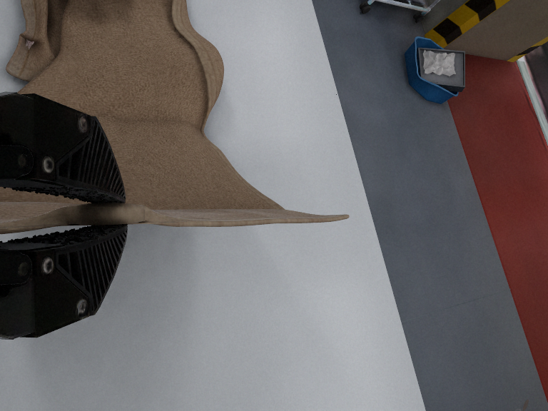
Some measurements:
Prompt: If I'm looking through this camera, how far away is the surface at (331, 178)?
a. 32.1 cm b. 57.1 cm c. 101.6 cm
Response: b. 57.1 cm

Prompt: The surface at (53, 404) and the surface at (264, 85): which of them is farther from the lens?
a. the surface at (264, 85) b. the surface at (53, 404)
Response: a. the surface at (264, 85)

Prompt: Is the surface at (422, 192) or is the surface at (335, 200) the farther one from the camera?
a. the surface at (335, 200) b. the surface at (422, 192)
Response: b. the surface at (422, 192)

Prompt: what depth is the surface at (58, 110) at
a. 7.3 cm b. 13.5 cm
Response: b. 13.5 cm

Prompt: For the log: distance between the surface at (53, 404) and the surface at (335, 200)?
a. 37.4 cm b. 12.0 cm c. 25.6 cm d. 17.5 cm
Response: a. 37.4 cm

